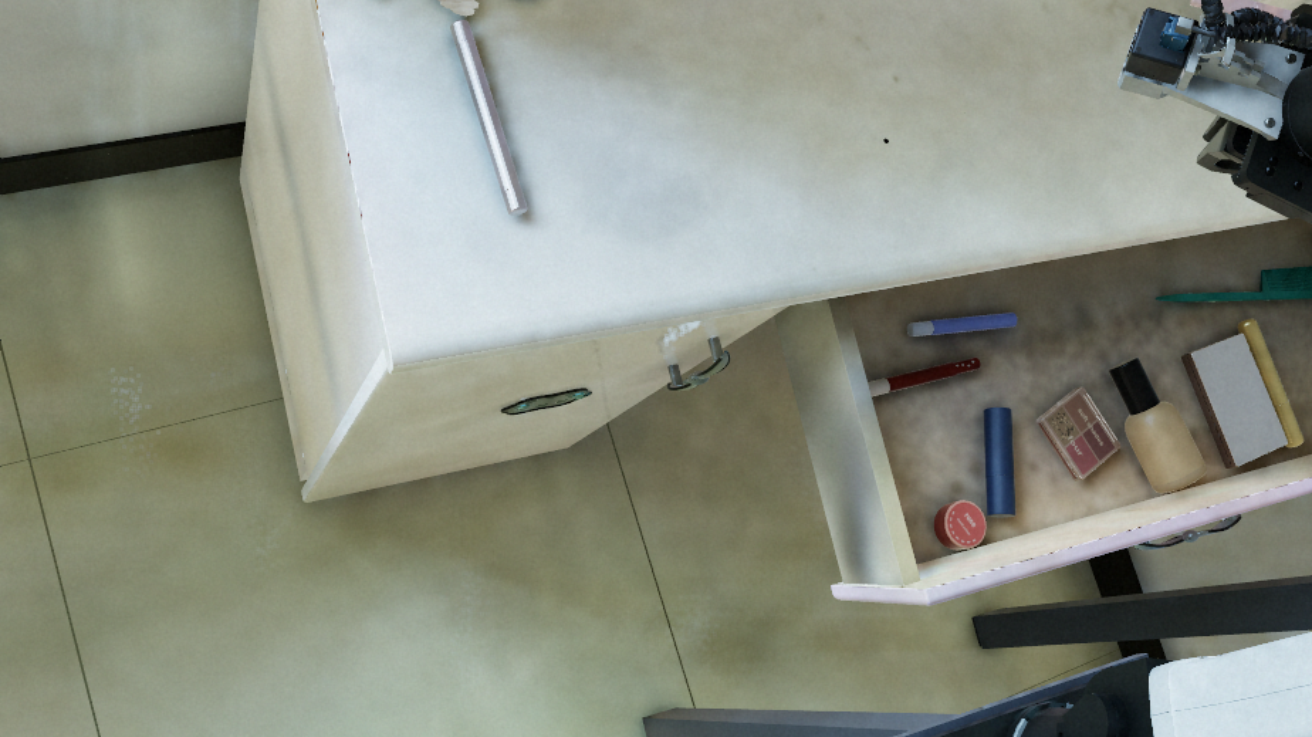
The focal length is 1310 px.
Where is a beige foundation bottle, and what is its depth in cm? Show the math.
Position in the image: (1166, 436)
Opposite edges: (1146, 410), (1184, 486)
Size in the image = √((1184 - 1146)² + (486 - 410)²) = 85 px
Real size ≈ 6.8 cm
Distance = focal length × real size / size in the image = 1310 × 6.8 / 85 = 104.8 cm
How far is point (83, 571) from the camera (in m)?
1.32
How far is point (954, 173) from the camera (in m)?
0.93
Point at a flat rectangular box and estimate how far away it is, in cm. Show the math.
Position in the image: (1238, 435)
Opposite edges: (1211, 344), (1257, 457)
Size in the image = √((1257 - 1211)² + (457 - 344)²) = 122 px
Real size ≈ 10.4 cm
Distance = focal length × real size / size in the image = 1310 × 10.4 / 122 = 111.7 cm
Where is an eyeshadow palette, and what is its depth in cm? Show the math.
Position in the image: (1085, 445)
Opposite edges: (1057, 402), (1099, 465)
Size in the image = √((1099 - 1057)² + (465 - 402)²) = 76 px
Real size ≈ 6.2 cm
Distance = focal length × real size / size in the image = 1310 × 6.2 / 76 = 106.9 cm
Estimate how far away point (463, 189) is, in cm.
78.8
